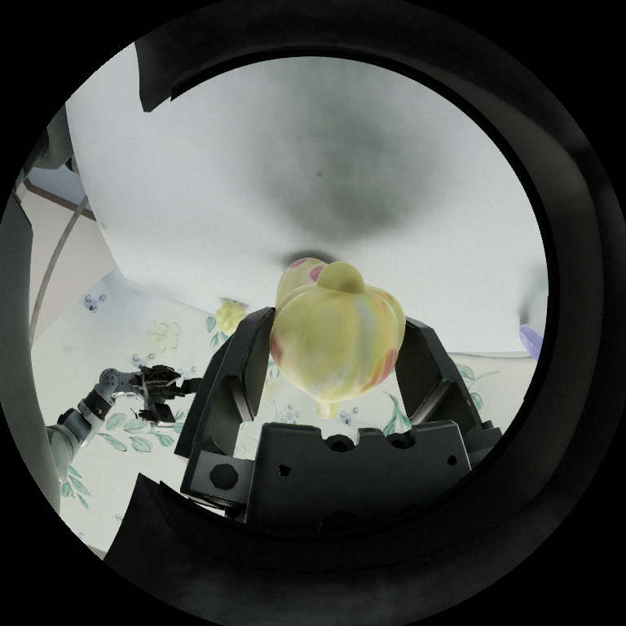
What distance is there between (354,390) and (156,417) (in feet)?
1.255

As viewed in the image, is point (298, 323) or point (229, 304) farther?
point (229, 304)

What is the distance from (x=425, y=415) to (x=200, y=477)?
7.6cm

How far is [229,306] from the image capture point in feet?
1.163

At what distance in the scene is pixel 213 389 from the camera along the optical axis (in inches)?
2.17

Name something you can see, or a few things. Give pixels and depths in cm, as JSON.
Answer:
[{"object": "yellow garlic bulb", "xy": [361, 343], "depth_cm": 7.4}]

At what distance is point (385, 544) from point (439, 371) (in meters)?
0.063

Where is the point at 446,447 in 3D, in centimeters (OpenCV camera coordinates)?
(2.2, 2.2, 2.7)

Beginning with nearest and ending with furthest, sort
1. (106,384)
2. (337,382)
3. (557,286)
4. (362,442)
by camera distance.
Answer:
(557,286) < (362,442) < (337,382) < (106,384)

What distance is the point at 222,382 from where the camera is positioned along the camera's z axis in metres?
0.058

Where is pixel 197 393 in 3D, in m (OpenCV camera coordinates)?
(-0.036, 0.025, 0.060)

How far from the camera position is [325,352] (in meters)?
0.073

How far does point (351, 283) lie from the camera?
8.5 cm

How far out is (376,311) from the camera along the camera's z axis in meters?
0.077

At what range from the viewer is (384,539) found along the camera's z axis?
9 millimetres

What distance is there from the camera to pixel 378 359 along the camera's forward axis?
73 mm

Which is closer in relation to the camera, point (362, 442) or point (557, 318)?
point (557, 318)

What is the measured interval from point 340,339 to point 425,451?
0.048m
